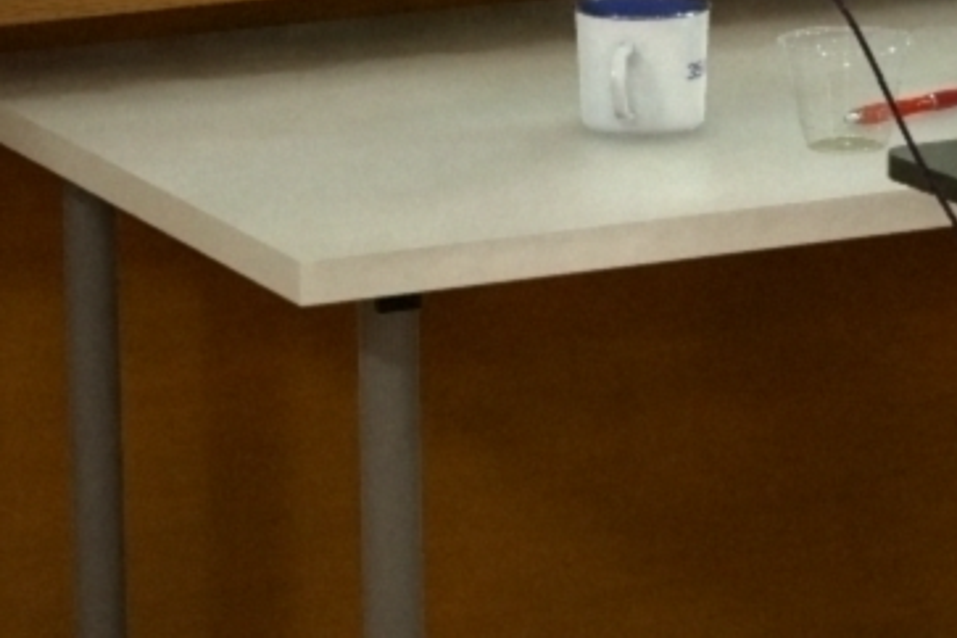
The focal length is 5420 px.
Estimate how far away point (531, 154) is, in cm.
377.7
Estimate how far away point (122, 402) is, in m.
4.292
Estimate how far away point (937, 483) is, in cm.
464.2
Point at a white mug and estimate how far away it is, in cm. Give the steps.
Location: (639, 72)
Edges: (580, 63), (705, 63)
Apparent span = 705 - 580 = 125 px
True span ≈ 8.9 cm
Distance = focal length · true span / apparent span = 5420 · 8.9 / 125 = 385.9 cm
